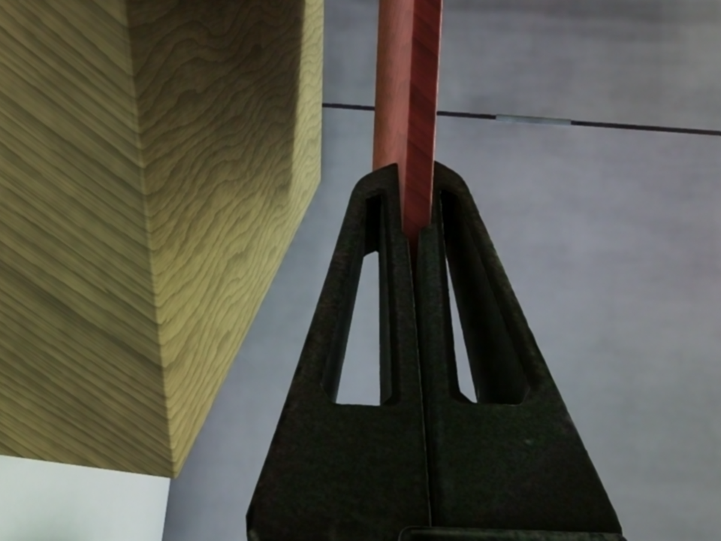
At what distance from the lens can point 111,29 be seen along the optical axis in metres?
0.134

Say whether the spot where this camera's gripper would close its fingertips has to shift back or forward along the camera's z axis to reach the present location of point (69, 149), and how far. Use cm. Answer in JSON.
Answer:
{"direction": "forward", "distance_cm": 2.5}

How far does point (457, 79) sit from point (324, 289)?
39.0cm

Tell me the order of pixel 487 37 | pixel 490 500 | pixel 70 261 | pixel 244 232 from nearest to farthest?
1. pixel 490 500
2. pixel 70 261
3. pixel 244 232
4. pixel 487 37

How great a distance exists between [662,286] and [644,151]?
8.3 cm

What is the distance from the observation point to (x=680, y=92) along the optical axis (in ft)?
1.455

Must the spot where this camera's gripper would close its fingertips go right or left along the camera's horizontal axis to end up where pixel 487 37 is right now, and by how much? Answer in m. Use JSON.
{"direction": "right", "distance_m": 0.074}

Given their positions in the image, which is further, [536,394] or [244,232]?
[244,232]

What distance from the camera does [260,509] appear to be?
66mm

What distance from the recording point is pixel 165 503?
427mm

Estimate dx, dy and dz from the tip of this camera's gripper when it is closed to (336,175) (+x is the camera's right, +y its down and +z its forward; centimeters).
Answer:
(-2.3, -4.7, 33.2)

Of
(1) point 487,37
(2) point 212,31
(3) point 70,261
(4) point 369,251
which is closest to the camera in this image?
(4) point 369,251

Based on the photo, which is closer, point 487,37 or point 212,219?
point 212,219

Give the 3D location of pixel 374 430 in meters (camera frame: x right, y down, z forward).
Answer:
(0.001, 0.016, 0.074)

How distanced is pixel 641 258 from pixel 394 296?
37.7 centimetres

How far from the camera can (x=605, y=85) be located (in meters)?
0.448

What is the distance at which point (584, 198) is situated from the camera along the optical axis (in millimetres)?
439

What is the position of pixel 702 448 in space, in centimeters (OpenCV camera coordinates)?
(19.5, 10.2, 41.3)

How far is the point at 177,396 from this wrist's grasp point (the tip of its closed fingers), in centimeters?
9.4

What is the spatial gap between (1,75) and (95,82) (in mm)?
20

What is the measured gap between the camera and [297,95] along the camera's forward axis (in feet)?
0.973

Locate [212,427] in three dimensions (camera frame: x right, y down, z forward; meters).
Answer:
(-0.091, 0.096, 0.437)

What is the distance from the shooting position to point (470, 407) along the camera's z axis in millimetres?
76

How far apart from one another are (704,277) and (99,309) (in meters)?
0.371

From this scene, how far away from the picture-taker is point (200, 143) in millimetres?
182

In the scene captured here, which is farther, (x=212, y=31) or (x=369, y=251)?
(x=212, y=31)

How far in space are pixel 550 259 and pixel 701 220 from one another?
0.301 feet
